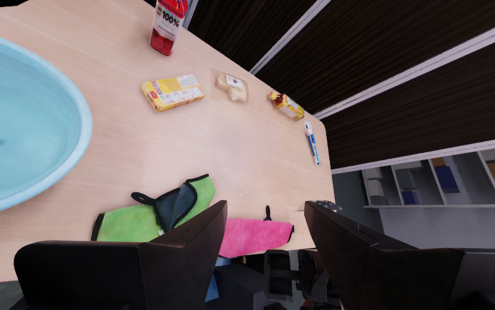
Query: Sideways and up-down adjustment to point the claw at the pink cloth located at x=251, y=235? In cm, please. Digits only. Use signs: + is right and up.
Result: -1, -28
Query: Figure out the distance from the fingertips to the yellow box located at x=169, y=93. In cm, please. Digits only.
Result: 44
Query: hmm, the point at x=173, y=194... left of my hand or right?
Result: left
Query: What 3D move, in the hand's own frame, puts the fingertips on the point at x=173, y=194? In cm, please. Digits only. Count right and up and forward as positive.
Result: -20, -12, 26
